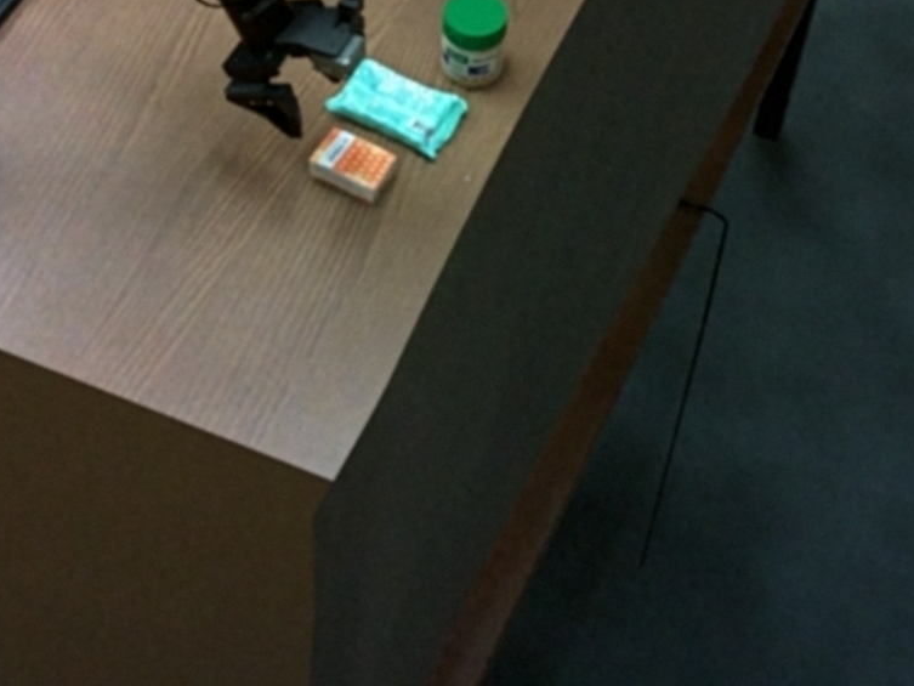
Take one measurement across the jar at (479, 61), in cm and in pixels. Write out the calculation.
Actual span ≈ 6.5 cm
Edges: (440, 59), (502, 63)
Span in the image = √((502 − 440)² + (63 − 59)²) = 62 px
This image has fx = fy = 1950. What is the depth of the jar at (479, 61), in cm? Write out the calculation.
Distance = focal length × actual span ÷ span in the image = 1950 × 6.5 ÷ 62 = 204.4 cm
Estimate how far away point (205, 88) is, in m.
2.025
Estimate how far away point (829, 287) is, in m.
2.844
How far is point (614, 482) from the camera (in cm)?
262.1
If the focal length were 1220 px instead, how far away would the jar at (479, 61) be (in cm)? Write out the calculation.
Distance = focal length × actual span ÷ span in the image = 1220 × 6.5 ÷ 62 = 127.9 cm
